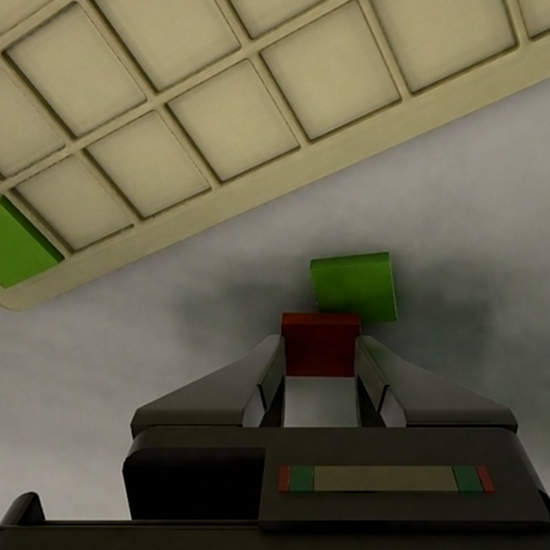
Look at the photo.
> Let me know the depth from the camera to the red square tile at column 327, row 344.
Approximately 17 centimeters
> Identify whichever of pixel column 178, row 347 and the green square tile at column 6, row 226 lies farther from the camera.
Pixel column 178, row 347
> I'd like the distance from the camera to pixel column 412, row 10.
Approximately 12 centimeters
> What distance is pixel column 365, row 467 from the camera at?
Approximately 9 centimeters
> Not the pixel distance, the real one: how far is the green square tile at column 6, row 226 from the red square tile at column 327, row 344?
Approximately 10 centimeters
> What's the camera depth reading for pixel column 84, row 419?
Approximately 24 centimeters
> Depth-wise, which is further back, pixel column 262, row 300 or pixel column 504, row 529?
Pixel column 262, row 300
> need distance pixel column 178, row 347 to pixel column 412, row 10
Approximately 14 centimeters
